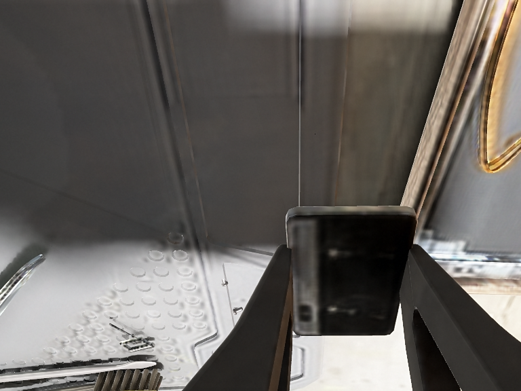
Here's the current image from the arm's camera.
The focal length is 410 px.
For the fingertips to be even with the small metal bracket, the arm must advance 0.022 meters.
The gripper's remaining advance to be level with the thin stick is 0.022 meters.
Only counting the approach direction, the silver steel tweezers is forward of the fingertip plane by 0.016 meters.
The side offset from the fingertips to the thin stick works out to 0.084 meters to the left.
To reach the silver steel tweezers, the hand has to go left.
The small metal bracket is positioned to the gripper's left.
